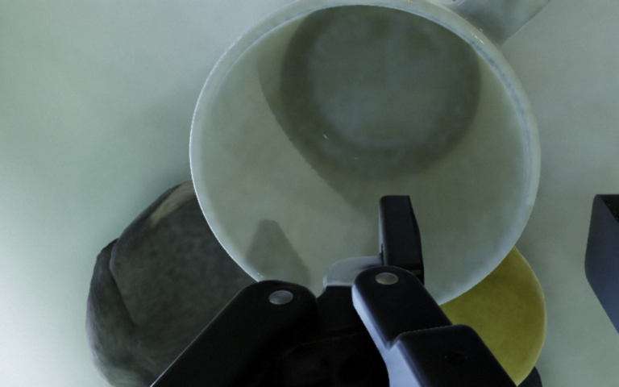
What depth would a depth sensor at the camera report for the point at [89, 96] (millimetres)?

About 301 mm.

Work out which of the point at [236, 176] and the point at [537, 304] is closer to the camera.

The point at [236, 176].

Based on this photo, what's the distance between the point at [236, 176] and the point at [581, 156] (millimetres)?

About 144 mm.

